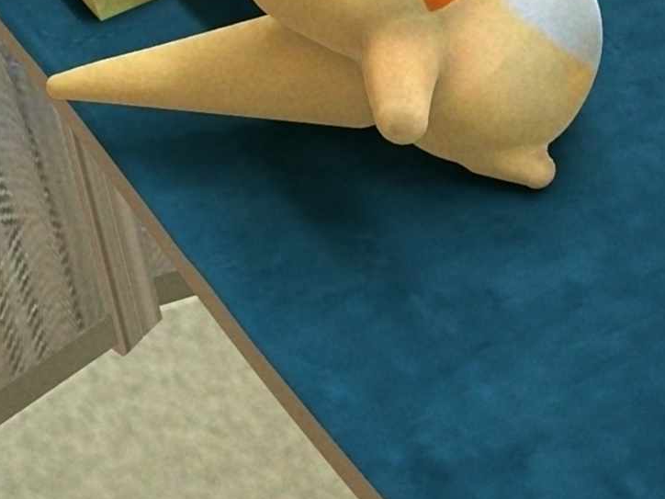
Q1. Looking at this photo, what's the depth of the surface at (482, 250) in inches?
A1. The range from the camera to the surface at (482, 250) is 40 in.

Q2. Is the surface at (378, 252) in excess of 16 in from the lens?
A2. Yes

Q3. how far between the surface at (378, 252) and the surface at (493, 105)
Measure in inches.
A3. The distance of the surface at (378, 252) from the surface at (493, 105) is about 3 in.

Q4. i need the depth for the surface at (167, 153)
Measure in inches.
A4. The camera is separated from the surface at (167, 153) by 43 in.

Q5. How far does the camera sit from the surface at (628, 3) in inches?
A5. The distance from the camera to the surface at (628, 3) is 45 in.

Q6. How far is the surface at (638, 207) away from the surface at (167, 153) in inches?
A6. The estimated distance from the surface at (167, 153) to the surface at (638, 207) is 9 in.

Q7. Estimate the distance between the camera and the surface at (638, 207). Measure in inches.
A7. From the viewpoint of this photo, the surface at (638, 207) is 41 in away.

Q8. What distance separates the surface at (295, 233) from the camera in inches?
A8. The range from the camera to the surface at (295, 233) is 41 in.

